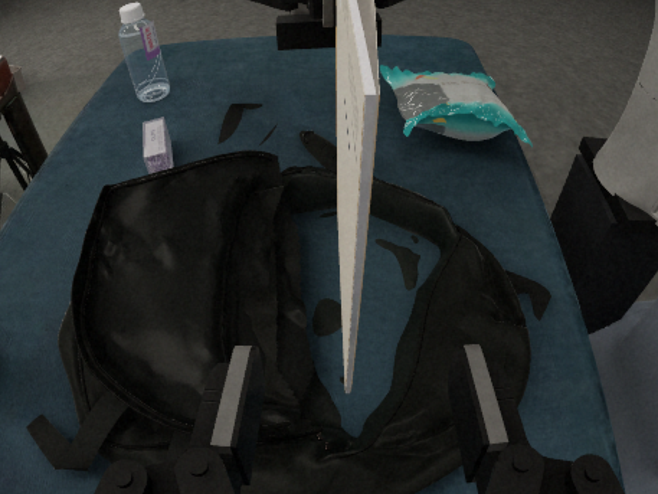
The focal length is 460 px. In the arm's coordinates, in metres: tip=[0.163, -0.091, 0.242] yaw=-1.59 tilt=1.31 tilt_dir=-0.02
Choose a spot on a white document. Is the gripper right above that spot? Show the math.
White document: pixel (357, 32)
Spot straight below the gripper: (350, 491)
Gap right in the picture ≈ 0.000 m
Gap up in the picture ≈ 0.058 m
Picture right, in the arm's axes = (cos(yaw), sin(yaw)) = (cos(-1.59), sin(-1.59)) = (-0.019, -1.000)
Picture up, in the arm's axes = (-sin(yaw), cos(yaw)) = (1.000, -0.019)
Move = gap right * picture right + gap up * picture up = 0.000 * (-0.019, -1.000) + 0.058 * (1.000, -0.019) = (0.058, -0.001) m
Goal = tip + move = (0.163, -0.091) + (0.058, -0.001) = (0.221, -0.092) m
Distance to move = sqrt(0.058^2 + (-0.001)^2) = 0.058 m
Lined up (within 0.02 m)? 0.058 >= 0.02, so no
